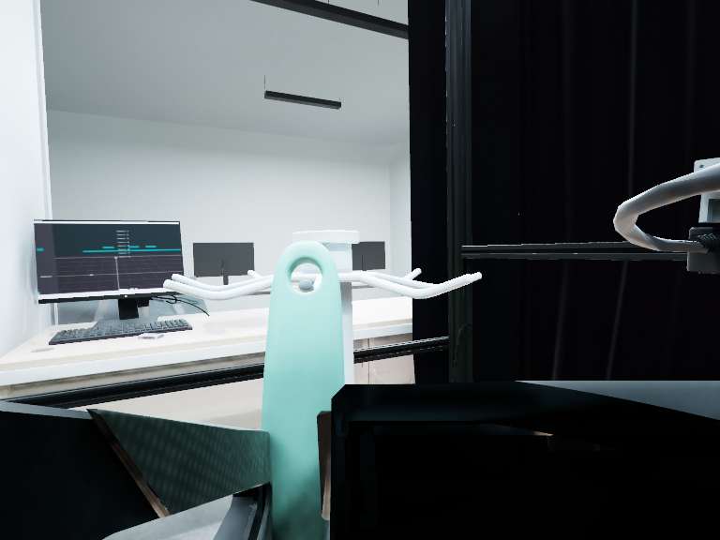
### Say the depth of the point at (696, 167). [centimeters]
18.6 centimeters

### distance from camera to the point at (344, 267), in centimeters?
14.4 centimeters

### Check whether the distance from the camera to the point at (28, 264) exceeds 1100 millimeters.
Yes

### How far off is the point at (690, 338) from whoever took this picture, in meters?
1.031 meters

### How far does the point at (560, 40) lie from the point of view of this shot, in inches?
56.9 inches

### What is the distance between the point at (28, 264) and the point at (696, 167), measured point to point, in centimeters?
185.2 centimeters

